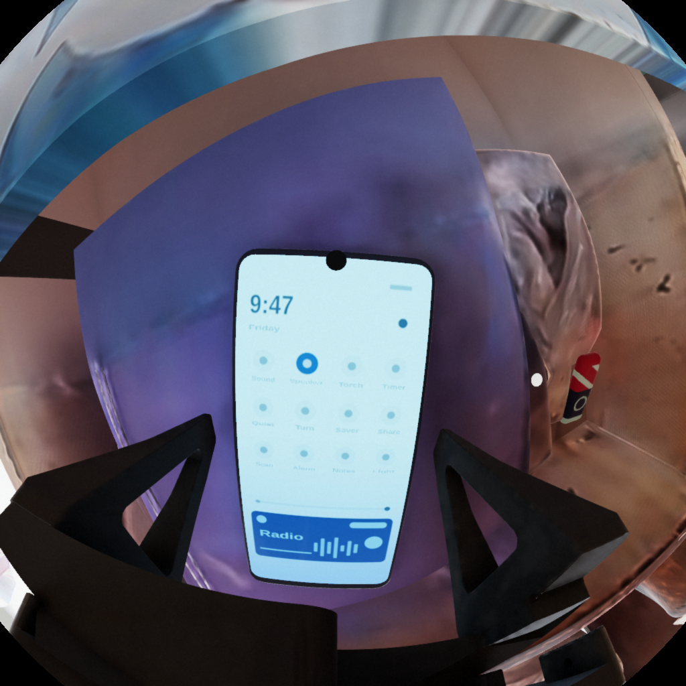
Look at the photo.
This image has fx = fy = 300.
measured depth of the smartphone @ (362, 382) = 0.106 m
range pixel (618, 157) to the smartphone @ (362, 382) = 0.182 m
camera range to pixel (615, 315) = 0.141 m
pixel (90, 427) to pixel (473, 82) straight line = 0.352 m
